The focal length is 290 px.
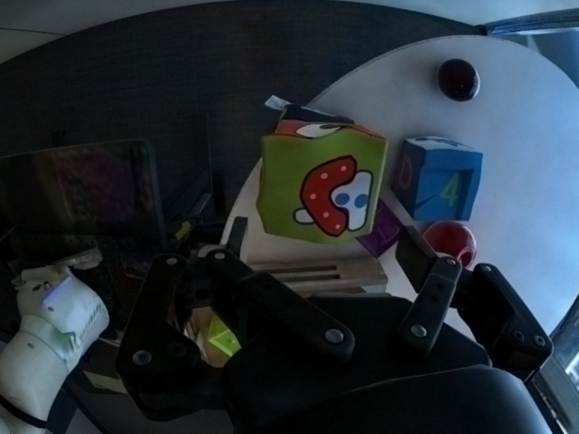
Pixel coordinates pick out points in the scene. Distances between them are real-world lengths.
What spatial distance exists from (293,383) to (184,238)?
0.46m

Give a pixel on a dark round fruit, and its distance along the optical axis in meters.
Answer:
[462,81], 0.265 meters

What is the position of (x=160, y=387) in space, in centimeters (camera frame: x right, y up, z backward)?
(-3.3, -4.4, -6.2)

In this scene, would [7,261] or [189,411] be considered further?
[7,261]

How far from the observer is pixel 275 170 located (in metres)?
0.19

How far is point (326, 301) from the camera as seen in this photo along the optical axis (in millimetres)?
95

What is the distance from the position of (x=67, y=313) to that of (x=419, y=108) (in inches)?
23.82

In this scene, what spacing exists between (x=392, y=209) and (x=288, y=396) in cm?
35.4

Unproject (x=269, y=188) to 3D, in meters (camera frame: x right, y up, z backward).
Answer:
(-0.014, 0.019, -0.196)

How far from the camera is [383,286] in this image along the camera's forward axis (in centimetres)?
36.8

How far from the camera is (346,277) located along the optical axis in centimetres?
37.2

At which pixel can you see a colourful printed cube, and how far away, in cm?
[315, 167], 19.0 cm

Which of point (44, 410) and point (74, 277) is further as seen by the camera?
point (74, 277)

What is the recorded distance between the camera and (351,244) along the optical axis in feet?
1.32

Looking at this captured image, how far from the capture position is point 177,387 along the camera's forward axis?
0.07m

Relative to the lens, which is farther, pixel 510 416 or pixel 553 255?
pixel 553 255

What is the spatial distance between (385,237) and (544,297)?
535 mm

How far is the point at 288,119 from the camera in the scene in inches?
10.37

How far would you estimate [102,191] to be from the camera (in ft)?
1.32
